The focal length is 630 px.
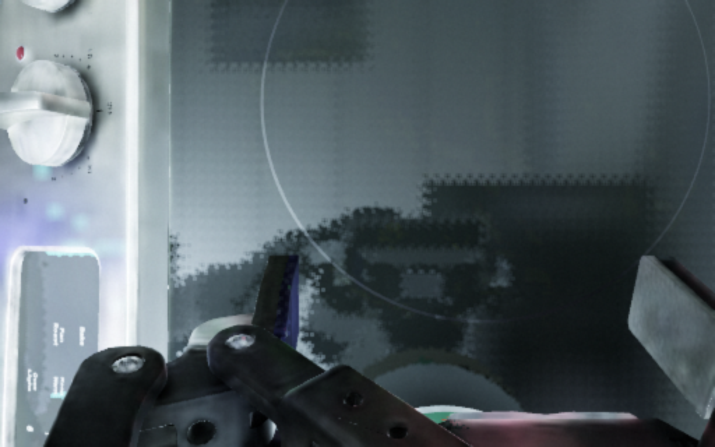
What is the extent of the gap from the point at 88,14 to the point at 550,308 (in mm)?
264

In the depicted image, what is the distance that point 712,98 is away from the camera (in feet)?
0.94

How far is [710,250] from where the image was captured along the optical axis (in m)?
0.29

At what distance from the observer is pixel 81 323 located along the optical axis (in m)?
0.32

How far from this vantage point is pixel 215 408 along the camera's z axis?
0.11 metres

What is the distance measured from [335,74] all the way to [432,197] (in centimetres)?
7.3

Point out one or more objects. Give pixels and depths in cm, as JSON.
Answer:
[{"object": "stove knob", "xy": [52, 88], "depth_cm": 29.9}]

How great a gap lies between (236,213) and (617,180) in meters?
0.18

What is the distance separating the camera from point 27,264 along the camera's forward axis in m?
0.34

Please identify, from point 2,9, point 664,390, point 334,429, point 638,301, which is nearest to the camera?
point 334,429

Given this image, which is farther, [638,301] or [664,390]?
[664,390]

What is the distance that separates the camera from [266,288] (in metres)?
0.14

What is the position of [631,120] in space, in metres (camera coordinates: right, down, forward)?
(0.125, -0.047, 0.289)

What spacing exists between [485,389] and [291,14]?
196mm

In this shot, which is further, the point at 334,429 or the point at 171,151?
the point at 171,151

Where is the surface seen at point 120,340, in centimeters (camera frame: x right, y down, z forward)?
(-11.1, 5.5, 29.8)

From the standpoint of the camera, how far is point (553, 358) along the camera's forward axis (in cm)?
28.9

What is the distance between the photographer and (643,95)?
0.29 m
